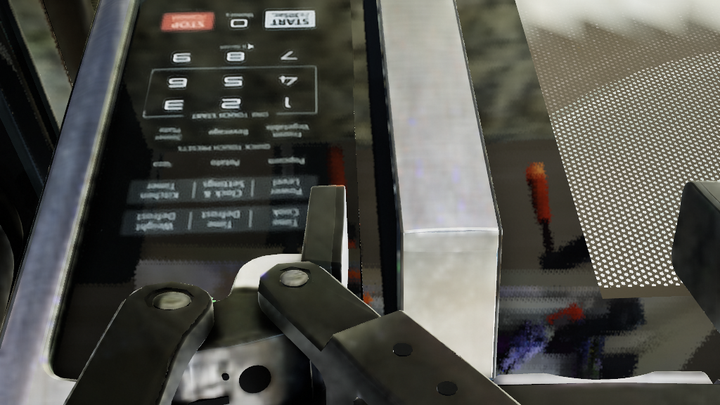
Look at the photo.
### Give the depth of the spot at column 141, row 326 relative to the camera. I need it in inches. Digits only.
4.2

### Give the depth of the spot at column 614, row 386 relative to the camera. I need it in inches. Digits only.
3.8

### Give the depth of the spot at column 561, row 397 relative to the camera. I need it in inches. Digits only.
3.8

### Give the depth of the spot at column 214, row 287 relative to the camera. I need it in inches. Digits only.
8.4

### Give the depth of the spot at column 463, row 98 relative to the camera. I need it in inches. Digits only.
8.2

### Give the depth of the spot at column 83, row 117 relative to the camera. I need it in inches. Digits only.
9.8

